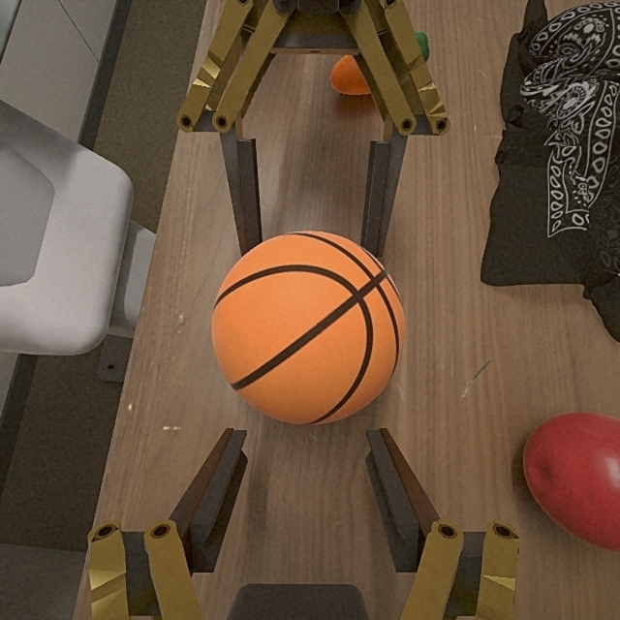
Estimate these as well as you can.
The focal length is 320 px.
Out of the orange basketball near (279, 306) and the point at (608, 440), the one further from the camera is the point at (608, 440).
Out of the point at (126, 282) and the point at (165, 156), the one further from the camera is the point at (165, 156).
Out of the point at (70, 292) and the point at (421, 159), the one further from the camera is the point at (70, 292).
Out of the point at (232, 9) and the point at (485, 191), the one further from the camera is the point at (485, 191).
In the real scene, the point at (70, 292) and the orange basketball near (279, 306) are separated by 44.0 centimeters, point to point.
